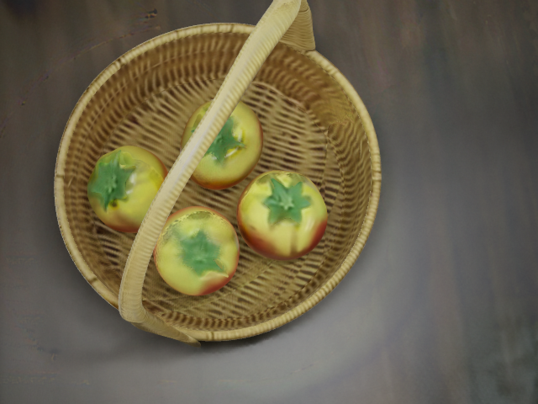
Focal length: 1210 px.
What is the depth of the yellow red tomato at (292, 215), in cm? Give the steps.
Actual span: about 7.3 cm
Opposite edges: (236, 215), (327, 215)
Span in pixels = 327 - 236 = 91 px
Depth = focal length * actual span / span in pixels = 1210 * 7.3 / 91 = 97.1 cm
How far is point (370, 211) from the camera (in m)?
0.935
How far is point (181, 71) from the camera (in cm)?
101.3
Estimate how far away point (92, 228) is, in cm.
100.1
